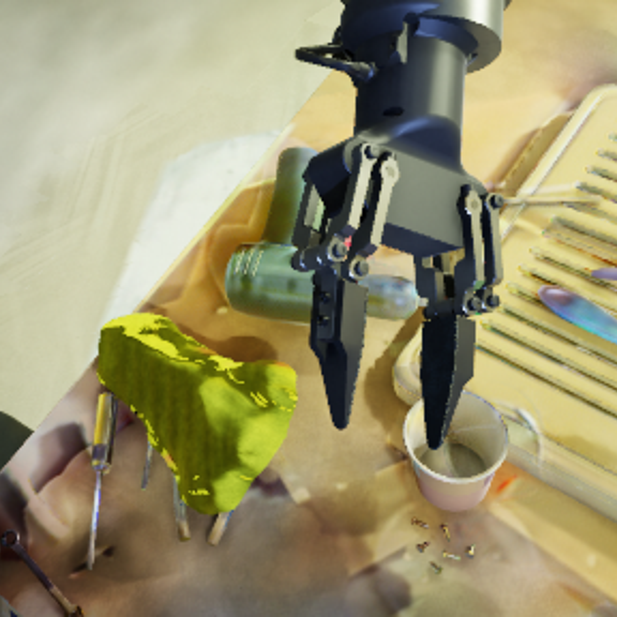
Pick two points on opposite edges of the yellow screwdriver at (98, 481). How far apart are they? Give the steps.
Physical size ≈ 15.5 cm
Endpoints: (87, 569), (110, 392)
Apparent size = √((110 − 87)² + (569 − 392)²) = 178 px
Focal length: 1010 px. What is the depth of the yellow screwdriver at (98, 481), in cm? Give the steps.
Distance = focal length × physical size / apparent size = 1010 × 15.5 / 178 = 87.9 cm
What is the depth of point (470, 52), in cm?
46.6
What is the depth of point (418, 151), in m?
0.451
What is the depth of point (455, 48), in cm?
45.7
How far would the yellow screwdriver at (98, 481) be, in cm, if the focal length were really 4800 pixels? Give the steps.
Distance = focal length × physical size / apparent size = 4800 × 15.5 / 178 = 418.0 cm
